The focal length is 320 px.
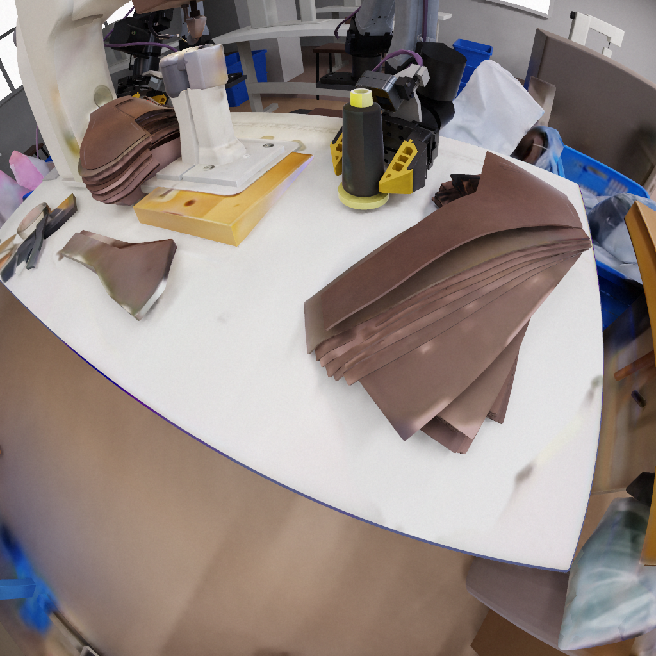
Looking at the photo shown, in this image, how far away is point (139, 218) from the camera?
14.55 inches

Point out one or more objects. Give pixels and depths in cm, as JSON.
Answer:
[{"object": "black thread cone", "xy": [355, 181], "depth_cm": 31.7}]

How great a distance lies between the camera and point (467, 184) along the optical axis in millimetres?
299

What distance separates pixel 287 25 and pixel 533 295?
209.9 centimetres

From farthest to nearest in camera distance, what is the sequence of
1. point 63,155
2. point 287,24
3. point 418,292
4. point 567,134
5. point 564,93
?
point 287,24 → point 567,134 → point 564,93 → point 63,155 → point 418,292

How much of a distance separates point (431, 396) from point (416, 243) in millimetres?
112

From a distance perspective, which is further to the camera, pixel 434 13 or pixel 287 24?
pixel 287 24

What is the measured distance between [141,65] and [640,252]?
961 mm

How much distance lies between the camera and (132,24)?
0.333m

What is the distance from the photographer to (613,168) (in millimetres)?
1043

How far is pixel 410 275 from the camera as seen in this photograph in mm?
208

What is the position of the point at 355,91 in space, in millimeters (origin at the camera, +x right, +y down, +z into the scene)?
(26, -225, 250)

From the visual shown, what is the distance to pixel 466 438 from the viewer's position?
204mm

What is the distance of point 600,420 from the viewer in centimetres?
21.2

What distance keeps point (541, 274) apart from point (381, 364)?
151 millimetres

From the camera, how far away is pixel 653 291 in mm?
286

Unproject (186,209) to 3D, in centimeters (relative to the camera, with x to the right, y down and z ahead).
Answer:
(-16.6, -13.9, 33.7)

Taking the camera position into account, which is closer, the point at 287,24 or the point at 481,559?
the point at 481,559
